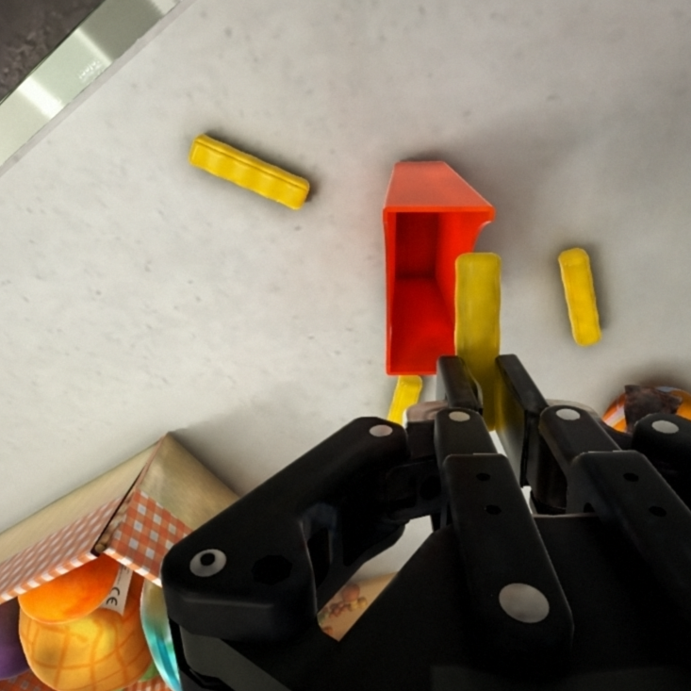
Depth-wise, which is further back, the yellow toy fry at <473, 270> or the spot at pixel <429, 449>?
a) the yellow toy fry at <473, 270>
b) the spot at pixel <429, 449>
a
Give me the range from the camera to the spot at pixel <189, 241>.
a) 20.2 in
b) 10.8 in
b
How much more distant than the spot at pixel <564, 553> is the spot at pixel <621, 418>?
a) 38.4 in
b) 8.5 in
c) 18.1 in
b
